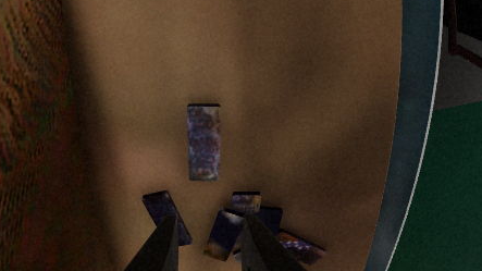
> Judging by the image, how wide do you think the flat rectangular block located at (204, 149) is (mm)?
10 mm
> What's the camera depth reading for the flat rectangular block located at (204, 149) (mm)?
It's 104 mm away.
